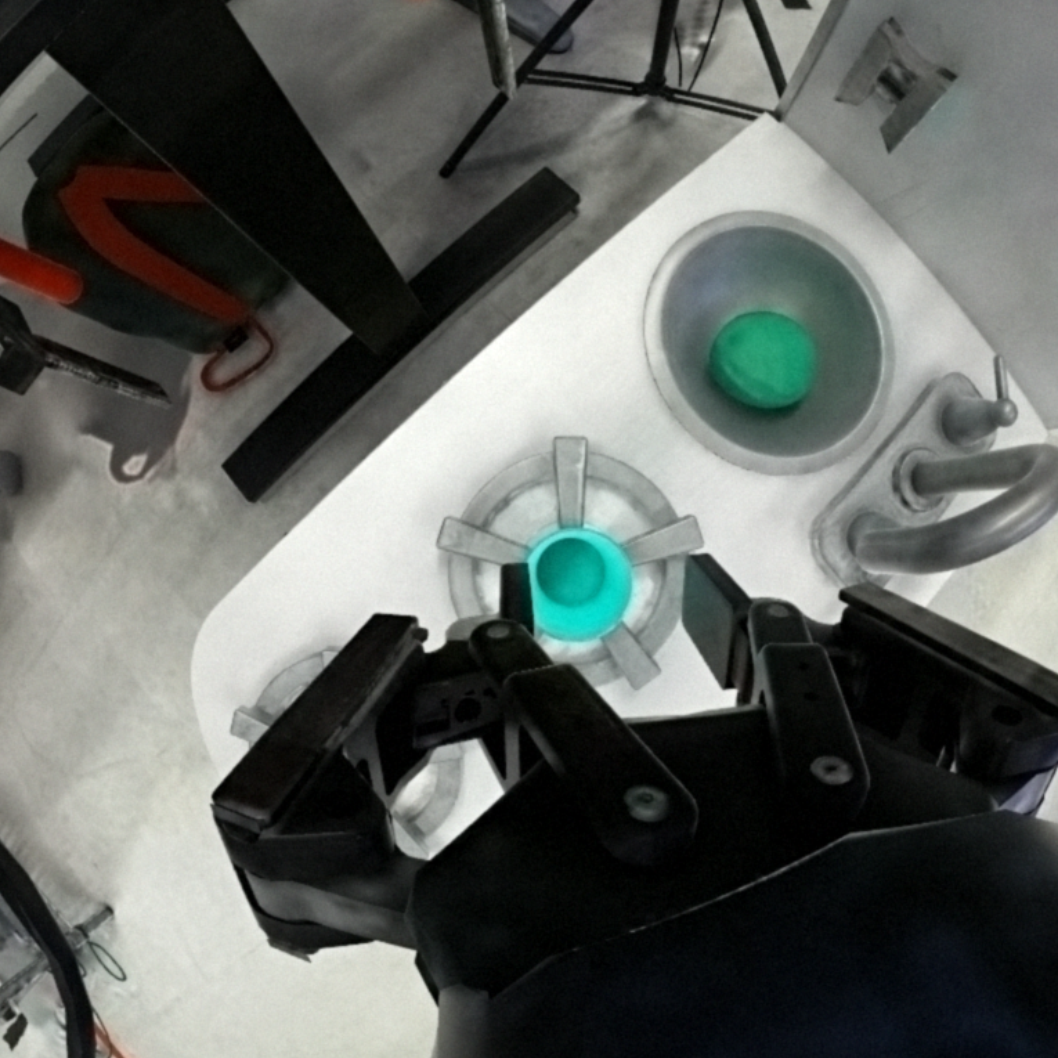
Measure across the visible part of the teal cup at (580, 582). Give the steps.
Real size ≈ 5.0 cm
Edge pixels: (571, 528), (591, 640)
Size in the image = sqrt((591 - 571)^2 + (640 - 528)^2) = 114 px
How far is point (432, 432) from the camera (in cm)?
35.3
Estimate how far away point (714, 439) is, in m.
0.339
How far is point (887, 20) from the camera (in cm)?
21.7
